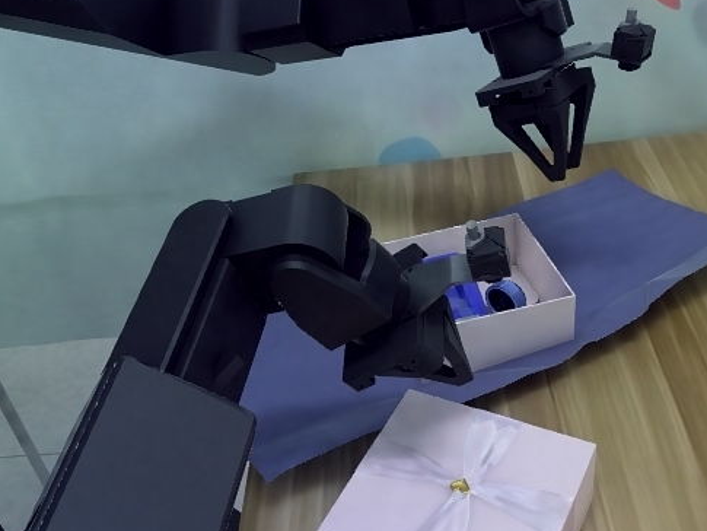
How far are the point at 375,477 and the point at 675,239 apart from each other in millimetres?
471

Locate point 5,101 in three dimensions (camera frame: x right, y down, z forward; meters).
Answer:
(-0.472, -0.222, 1.113)

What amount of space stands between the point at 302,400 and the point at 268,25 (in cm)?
36.0

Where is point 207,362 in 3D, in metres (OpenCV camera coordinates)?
(-0.084, 0.056, 0.477)

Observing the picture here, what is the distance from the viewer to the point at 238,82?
1.08 metres

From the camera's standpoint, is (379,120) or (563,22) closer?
(563,22)

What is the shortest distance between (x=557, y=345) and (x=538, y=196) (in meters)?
0.29

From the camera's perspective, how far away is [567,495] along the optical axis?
0.59m

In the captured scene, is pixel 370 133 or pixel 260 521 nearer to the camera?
pixel 260 521

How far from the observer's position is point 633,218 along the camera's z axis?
95.4cm

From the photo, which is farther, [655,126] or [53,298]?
[53,298]

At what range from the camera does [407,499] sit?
60.6cm

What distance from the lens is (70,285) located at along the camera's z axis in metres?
1.33

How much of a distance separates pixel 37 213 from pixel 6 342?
0.977 feet

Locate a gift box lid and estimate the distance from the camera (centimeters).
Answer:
[416, 505], 60.1 centimeters

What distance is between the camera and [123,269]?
1297 millimetres

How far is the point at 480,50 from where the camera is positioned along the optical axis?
1041mm

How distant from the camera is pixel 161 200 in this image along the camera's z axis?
1205mm
